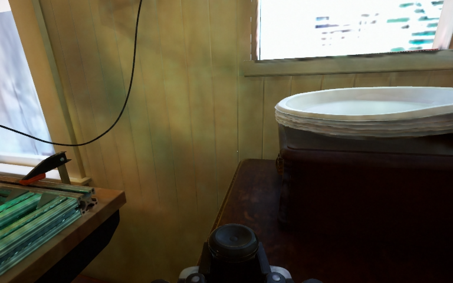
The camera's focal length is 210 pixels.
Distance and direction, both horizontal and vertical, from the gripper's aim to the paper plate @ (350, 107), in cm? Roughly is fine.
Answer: 22 cm right; 14 cm up
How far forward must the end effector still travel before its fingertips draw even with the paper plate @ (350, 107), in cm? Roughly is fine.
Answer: approx. 21 cm
